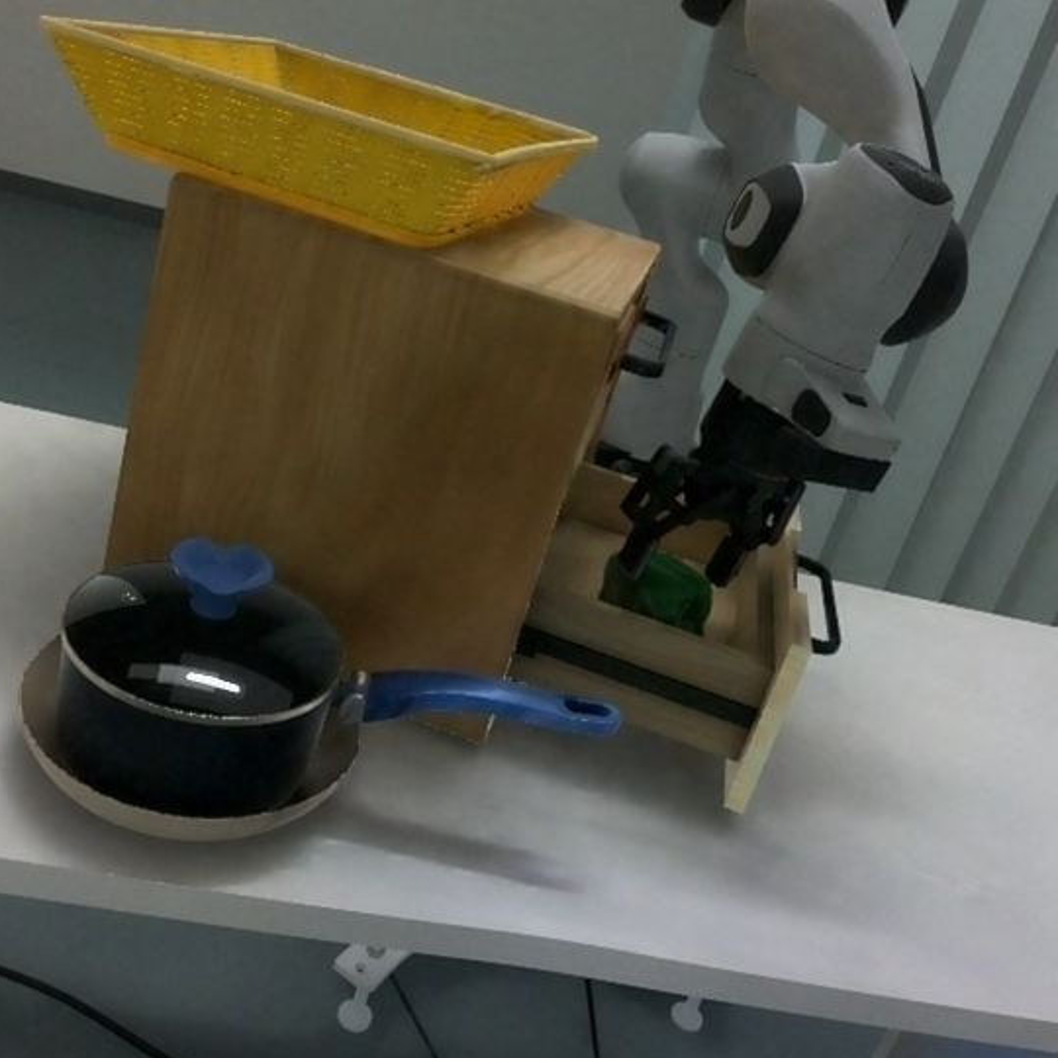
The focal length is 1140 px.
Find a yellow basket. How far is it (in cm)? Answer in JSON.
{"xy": [310, 114], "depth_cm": 71.1}
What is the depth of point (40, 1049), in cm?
133.9
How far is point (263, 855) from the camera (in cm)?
67.5
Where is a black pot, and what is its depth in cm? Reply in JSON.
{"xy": [114, 735], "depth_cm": 64.3}
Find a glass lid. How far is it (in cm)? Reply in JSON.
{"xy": [153, 647], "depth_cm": 65.4}
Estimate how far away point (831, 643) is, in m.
0.840
